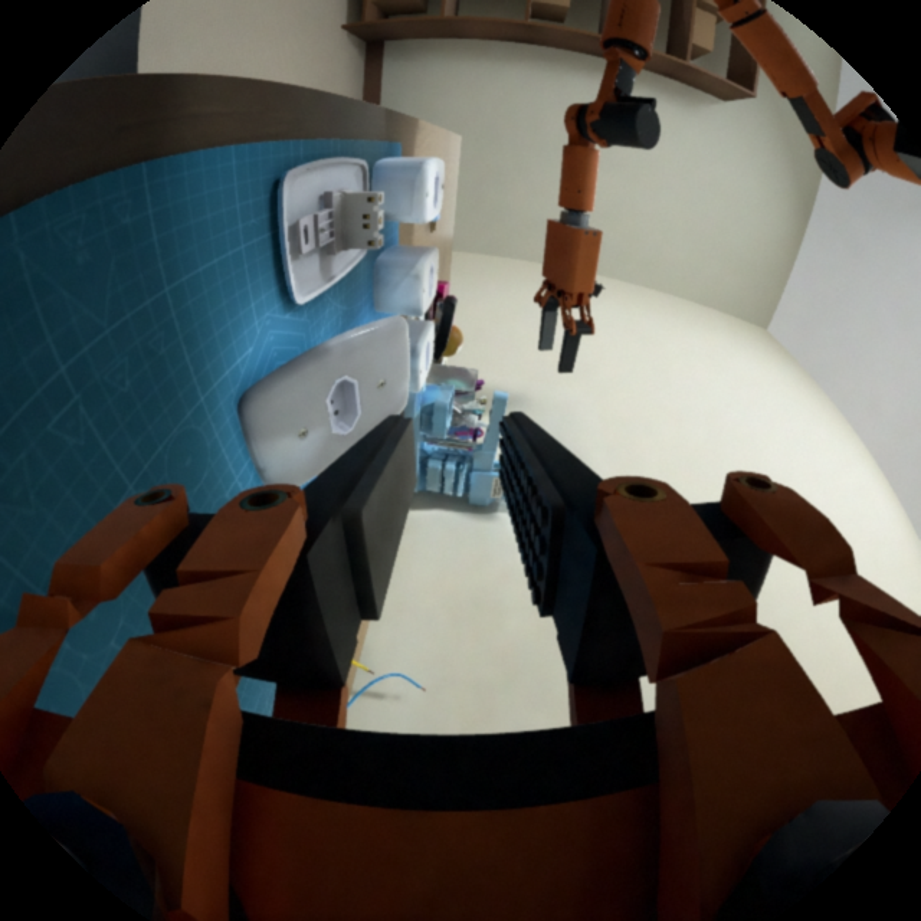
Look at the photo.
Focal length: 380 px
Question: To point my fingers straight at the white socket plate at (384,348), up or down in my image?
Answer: Up

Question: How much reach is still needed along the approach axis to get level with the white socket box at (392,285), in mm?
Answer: 244 mm

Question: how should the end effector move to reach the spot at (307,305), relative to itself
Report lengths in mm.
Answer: Left 93 mm; up 58 mm; forward 124 mm

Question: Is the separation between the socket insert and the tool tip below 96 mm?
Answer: No

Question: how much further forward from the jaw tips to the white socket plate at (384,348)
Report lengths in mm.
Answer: 126 mm

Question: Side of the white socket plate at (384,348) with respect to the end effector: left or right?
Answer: Left

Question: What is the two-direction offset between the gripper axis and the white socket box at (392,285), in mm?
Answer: Left 59 mm; up 83 mm

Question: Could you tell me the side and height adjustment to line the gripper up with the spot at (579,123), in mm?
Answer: Right 134 mm; up 296 mm

